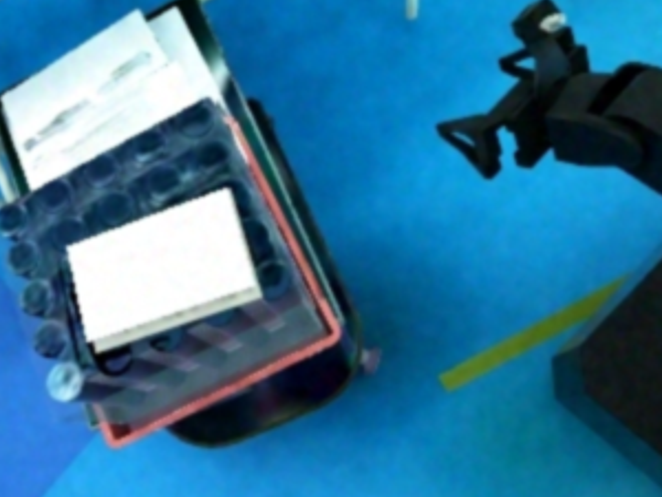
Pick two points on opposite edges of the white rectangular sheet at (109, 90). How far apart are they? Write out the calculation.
True size ≈ 35.6 cm
Edge pixels: (9, 127), (202, 56)
Size in pixels = √((202 - 9)² + (127 - 56)²) = 206 px
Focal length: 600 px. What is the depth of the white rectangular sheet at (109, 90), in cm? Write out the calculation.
Distance from the camera = focal length · true size / size in pixels = 600 · 35.6 / 206 = 103.7 cm
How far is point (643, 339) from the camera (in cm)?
105.9
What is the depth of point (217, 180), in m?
0.770
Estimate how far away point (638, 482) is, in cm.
122.4
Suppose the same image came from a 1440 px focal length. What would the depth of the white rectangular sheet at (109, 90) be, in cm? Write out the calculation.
Distance from the camera = focal length · true size / size in pixels = 1440 · 35.6 / 206 = 248.9 cm
